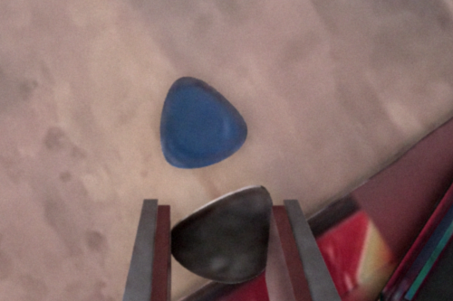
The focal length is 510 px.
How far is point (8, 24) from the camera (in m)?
0.181
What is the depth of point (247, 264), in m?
0.129
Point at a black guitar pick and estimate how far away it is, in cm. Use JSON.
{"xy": [238, 229], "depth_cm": 12.4}
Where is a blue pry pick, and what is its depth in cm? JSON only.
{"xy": [207, 140], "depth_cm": 17.3}
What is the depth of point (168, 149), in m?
0.172
